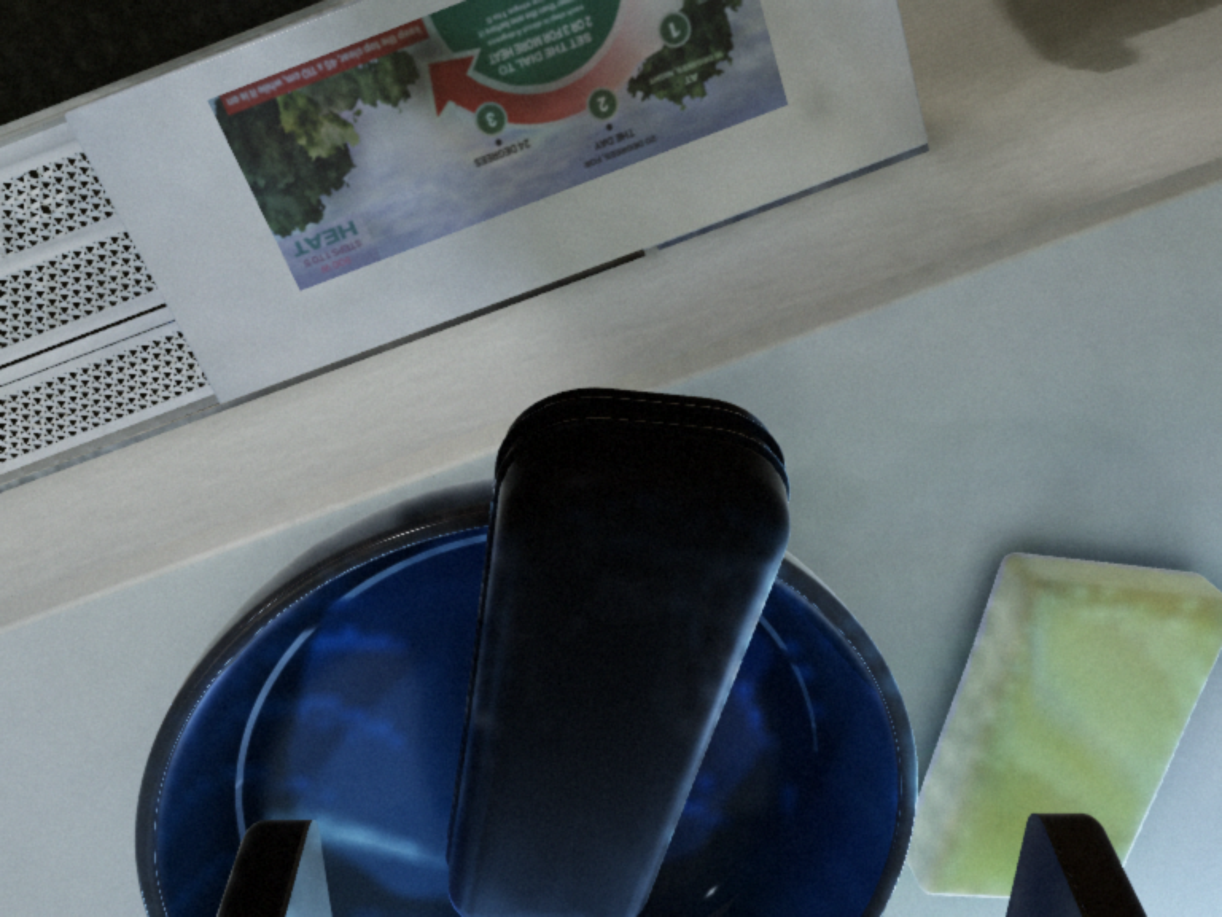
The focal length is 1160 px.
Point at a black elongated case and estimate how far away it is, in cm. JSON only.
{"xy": [581, 792], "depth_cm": 26.4}
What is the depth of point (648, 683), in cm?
23.6
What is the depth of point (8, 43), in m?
0.961
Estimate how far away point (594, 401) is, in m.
0.213
